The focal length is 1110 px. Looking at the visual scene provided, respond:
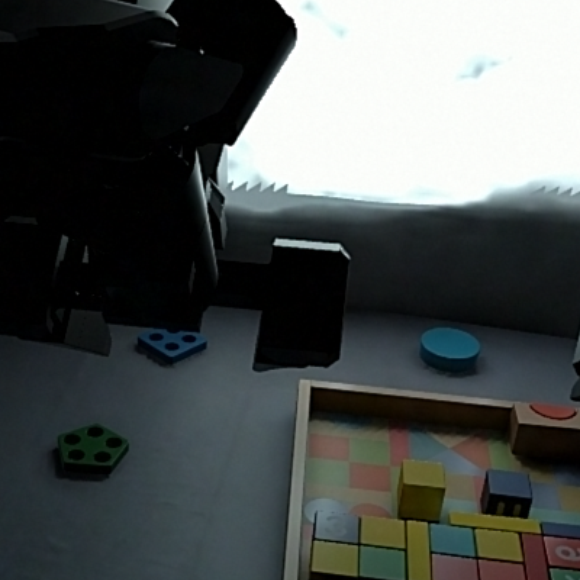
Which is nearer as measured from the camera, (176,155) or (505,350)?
(176,155)

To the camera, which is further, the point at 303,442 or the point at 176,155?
the point at 303,442

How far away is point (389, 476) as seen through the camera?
0.81m

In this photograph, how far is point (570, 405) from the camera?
92.8 centimetres

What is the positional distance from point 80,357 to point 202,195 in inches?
18.32

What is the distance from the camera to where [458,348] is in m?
0.96

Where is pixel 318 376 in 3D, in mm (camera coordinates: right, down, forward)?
(24, 72, 932)

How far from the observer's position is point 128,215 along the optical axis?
1.465ft

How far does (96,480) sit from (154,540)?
7.5cm

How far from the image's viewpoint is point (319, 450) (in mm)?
831

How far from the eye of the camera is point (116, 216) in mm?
440

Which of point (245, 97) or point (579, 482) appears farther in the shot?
point (579, 482)

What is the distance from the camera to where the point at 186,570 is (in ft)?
2.34

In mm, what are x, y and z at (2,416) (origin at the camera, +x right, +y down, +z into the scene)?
(-221, 97, 841)

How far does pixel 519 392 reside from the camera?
36.94 inches

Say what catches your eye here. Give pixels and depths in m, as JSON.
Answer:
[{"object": "light blue block", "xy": [454, 535], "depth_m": 0.716}, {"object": "wooden block", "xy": [570, 440], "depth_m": 0.840}, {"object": "red block", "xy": [457, 579], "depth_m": 0.680}]

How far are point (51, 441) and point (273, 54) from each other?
42.2cm

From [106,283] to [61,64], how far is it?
155 millimetres
